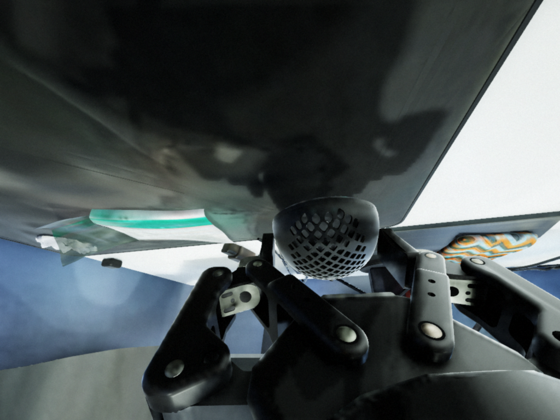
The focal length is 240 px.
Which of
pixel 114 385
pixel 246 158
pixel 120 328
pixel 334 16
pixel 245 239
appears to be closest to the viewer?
pixel 334 16

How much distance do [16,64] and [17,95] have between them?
0.80 inches

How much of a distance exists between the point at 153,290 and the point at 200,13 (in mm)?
556

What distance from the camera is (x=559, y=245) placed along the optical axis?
1.195 ft

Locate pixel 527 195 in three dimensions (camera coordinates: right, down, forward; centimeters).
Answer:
(22.3, -1.3, 21.5)

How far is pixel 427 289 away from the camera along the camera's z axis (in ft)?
0.291

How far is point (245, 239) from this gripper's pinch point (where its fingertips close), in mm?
146

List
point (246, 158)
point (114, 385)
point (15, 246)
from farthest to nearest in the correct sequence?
point (114, 385) > point (15, 246) > point (246, 158)

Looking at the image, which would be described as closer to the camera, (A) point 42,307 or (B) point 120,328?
(A) point 42,307

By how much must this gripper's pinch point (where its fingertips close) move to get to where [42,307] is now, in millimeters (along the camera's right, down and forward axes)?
(-365, 115, 162)

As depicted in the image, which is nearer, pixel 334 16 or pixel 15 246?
pixel 334 16

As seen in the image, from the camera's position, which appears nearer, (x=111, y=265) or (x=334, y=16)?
(x=334, y=16)

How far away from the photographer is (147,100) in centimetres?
11.3

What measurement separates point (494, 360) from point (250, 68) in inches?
5.12

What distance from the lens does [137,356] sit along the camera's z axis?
1.291 feet

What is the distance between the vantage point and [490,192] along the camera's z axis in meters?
0.209

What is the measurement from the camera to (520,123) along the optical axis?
13.6 cm

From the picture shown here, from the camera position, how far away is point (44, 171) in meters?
0.162

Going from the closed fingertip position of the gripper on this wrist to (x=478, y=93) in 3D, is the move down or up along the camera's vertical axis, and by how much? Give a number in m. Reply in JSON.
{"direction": "up", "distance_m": 0.077}

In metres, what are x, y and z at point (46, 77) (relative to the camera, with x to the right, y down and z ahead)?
(-0.100, -0.056, 0.102)

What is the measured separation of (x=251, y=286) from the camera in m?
0.114

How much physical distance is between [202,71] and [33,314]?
1.400 ft

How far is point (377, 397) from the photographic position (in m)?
0.039

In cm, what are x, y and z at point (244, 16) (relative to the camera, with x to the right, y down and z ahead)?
(-1.3, -6.7, 8.3)

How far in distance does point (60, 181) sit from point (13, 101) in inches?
2.97

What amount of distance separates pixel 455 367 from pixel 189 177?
0.169 metres

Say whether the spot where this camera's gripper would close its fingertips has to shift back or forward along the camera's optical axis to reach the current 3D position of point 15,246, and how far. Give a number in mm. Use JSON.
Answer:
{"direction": "forward", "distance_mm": 145}
